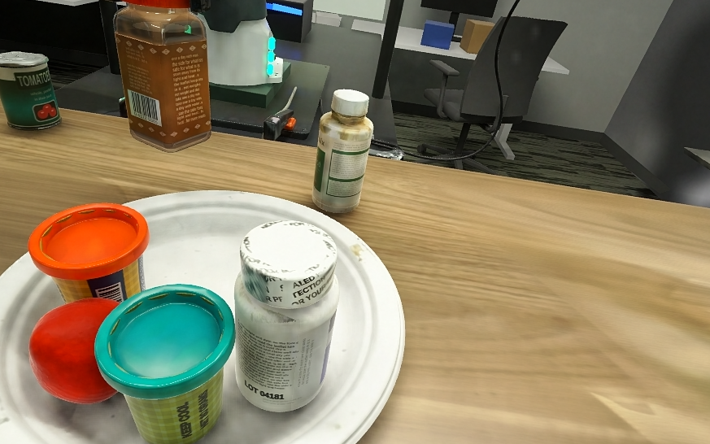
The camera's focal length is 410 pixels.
The red capped spice bottle @ (146,46) is at a depth of 242 millimeters.
The picture puts the green can @ (35,111) at a depth of 374 millimeters.
Along the camera's viewing axis, pixel (519,417) is 218 millimeters out.
Comparing pixel (640,310) and pixel (339,422), the more distant object is pixel (640,310).
The z-distance from the camera to pixel (245,76) is 719 millimeters.
Comparing pixel (296,385) with pixel (441,300), the object at greater depth is pixel (441,300).
The camera sees pixel (329,172) at a depth of 323 millimeters.
